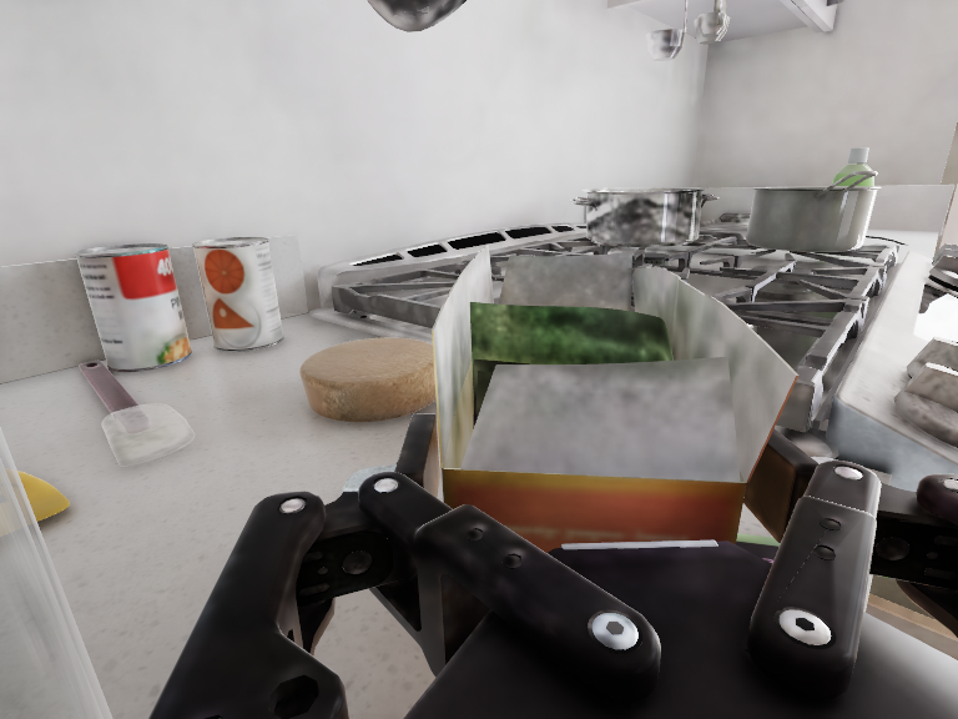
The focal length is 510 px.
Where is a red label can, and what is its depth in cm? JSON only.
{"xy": [122, 303], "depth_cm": 46.8}
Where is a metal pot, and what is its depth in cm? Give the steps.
Position in the image: (783, 217)
Opposite edges: (813, 186), (813, 251)
Apparent span = 251 - 186 = 65 px
Physical span ≈ 9.6 cm
Distance = focal length * physical span / apparent span = 510 * 9.6 / 65 = 75.3 cm
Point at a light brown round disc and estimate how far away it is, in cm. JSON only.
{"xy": [409, 385], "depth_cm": 37.6}
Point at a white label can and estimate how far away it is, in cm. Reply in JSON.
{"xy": [238, 270], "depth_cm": 51.3}
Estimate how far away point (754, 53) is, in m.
1.476
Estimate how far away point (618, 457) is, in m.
0.113
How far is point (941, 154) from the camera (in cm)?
127.9
